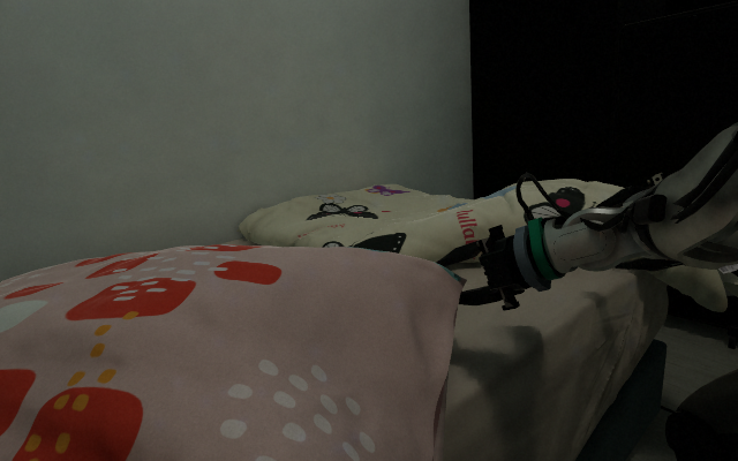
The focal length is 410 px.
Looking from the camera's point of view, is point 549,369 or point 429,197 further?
point 429,197

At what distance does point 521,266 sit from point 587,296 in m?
0.315

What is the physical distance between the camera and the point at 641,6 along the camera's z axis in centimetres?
140.1

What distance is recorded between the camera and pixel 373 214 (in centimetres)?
110.2

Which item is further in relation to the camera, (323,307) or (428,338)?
(428,338)

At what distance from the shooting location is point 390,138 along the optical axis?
1507 millimetres

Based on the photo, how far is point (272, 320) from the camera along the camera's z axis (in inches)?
11.76

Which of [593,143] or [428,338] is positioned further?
[593,143]

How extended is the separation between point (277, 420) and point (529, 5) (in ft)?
5.470

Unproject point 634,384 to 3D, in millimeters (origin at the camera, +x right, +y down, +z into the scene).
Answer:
(535, 310, 826)

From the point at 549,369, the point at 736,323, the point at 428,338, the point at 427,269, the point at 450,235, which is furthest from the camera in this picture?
the point at 736,323

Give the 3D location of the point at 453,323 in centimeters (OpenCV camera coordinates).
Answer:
(8.7, 9.5, 42.1)

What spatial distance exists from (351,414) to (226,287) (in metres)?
0.134

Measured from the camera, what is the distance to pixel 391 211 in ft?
3.731

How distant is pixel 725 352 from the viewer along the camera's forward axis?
1231mm

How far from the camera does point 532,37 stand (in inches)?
58.73

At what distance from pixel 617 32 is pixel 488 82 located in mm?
473

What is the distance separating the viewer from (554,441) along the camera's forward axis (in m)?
0.544

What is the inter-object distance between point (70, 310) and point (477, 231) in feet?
2.086

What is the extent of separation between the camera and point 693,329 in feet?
4.485

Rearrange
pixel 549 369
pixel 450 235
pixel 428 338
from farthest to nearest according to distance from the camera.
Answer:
pixel 450 235, pixel 549 369, pixel 428 338

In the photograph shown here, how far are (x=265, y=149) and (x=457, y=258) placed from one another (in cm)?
88.6

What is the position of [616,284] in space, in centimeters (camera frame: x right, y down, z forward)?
(41.5, 9.0, 68.8)
